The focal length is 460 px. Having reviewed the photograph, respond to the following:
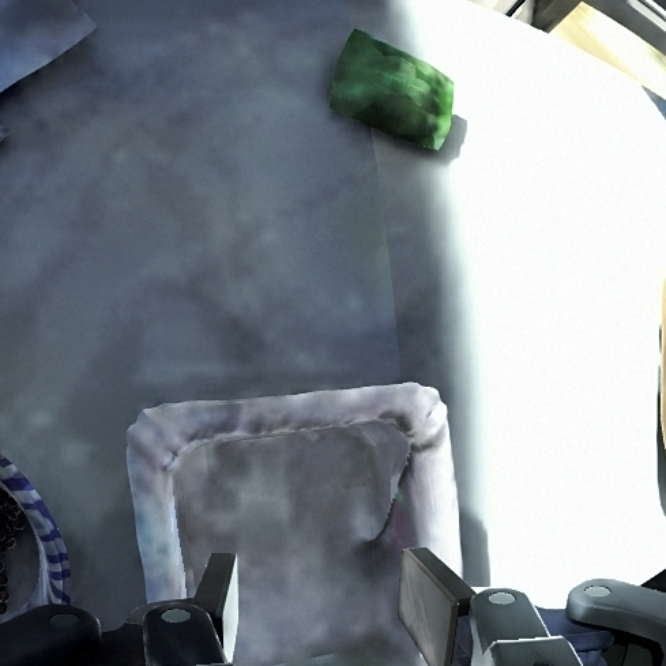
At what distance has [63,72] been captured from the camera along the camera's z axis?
26.0 cm

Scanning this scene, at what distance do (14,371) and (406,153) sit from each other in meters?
0.32

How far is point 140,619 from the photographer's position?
7.0 centimetres

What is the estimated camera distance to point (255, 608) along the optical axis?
8.98 inches

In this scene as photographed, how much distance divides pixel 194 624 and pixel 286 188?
27.9cm

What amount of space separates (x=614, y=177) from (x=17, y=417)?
23.51 inches

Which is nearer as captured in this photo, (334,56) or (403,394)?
(403,394)

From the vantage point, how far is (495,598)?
0.235ft

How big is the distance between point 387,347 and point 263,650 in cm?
20.8

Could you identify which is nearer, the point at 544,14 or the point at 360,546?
the point at 360,546

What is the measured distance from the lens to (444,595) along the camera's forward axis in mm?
81

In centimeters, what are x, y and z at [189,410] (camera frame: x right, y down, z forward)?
(-5.6, 3.1, 17.4)

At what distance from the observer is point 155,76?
28.3cm

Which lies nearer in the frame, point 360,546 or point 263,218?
point 360,546

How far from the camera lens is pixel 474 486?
1.019ft

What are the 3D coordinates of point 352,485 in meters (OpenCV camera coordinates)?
(0.012, 0.089, 0.259)

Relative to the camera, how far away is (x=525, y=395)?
0.34 meters
